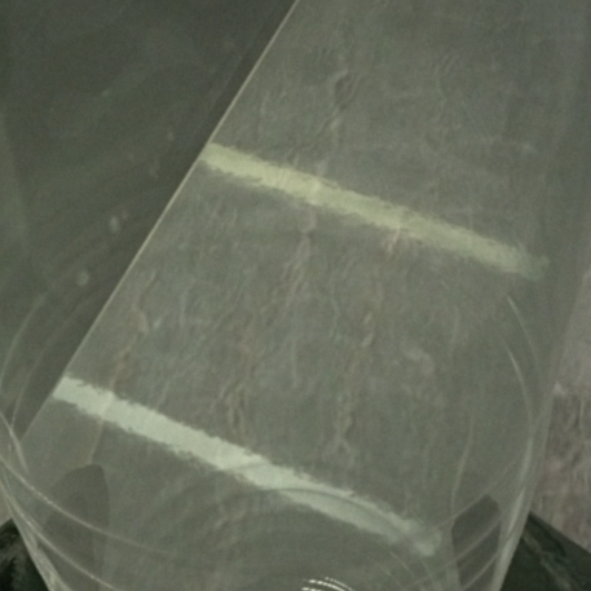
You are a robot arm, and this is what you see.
The spot at (561, 428) appears at a camera distance of 8.5 inches.
The distance between the lens and the spot at (590, 267) is 9.4 inches.
From the viewpoint of this photo, the spot at (580, 433) is 8.5 inches away.
Out of the spot at (551, 519) and the spot at (8, 567), closest to the camera is the spot at (8, 567).
The distance between the lens and the spot at (578, 439) is 8.5 inches.
